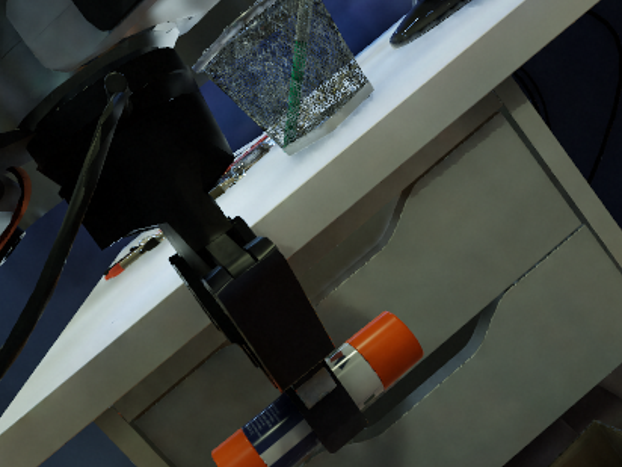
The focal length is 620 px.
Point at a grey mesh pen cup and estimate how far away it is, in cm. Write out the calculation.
Position in the image: (326, 126)
Edges: (241, 10), (344, 119)
Span in the image = √((344 - 241)² + (119 - 10)²) = 150 px
Real span ≈ 11.4 cm
Distance = focal length · real span / span in the image = 620 · 11.4 / 150 = 47.1 cm
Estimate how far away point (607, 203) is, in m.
1.241
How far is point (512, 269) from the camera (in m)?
0.432
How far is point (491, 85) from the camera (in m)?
0.395
